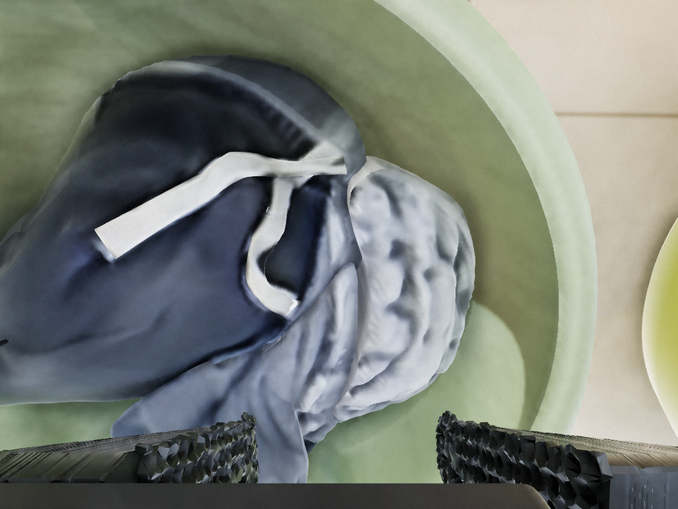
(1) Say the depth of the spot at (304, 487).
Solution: about 5.1 cm
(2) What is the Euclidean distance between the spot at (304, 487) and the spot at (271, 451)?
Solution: about 22.1 cm
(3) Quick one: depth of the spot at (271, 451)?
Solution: about 25.2 cm
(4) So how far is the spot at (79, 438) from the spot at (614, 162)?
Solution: about 41.6 cm
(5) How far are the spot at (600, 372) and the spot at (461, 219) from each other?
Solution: about 23.1 cm
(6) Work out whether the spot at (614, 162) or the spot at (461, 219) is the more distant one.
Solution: the spot at (614, 162)
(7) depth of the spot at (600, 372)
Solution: about 37.4 cm
